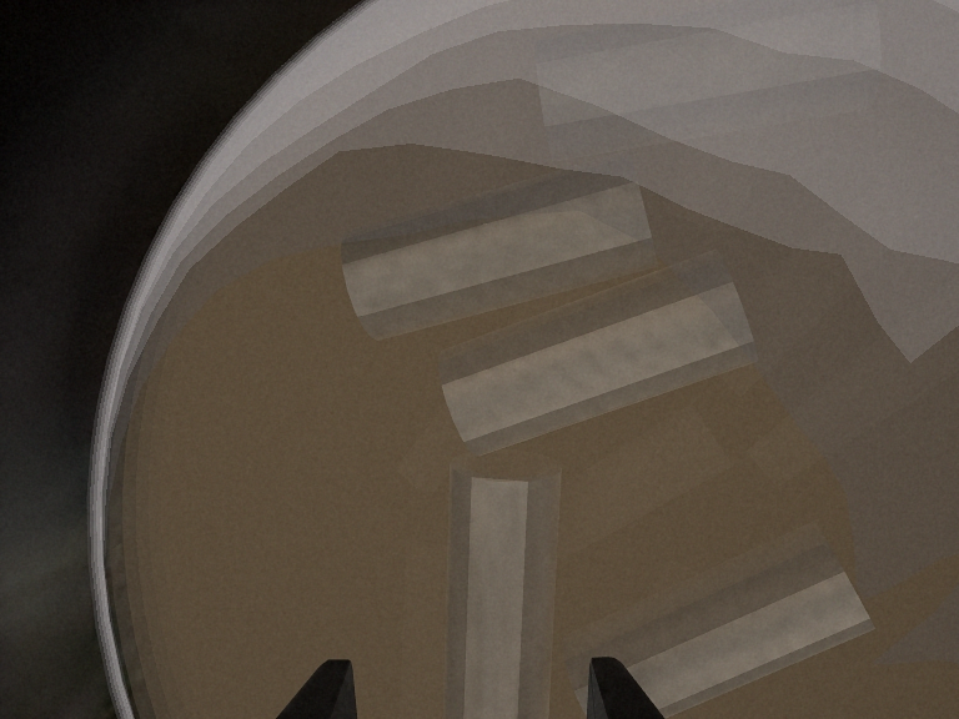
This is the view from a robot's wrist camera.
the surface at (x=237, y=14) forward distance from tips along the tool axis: 3.2 cm
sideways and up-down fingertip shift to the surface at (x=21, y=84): 4.3 cm to the left, 6.7 cm up
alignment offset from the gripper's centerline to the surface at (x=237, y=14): 2.7 cm to the left, 7.2 cm up
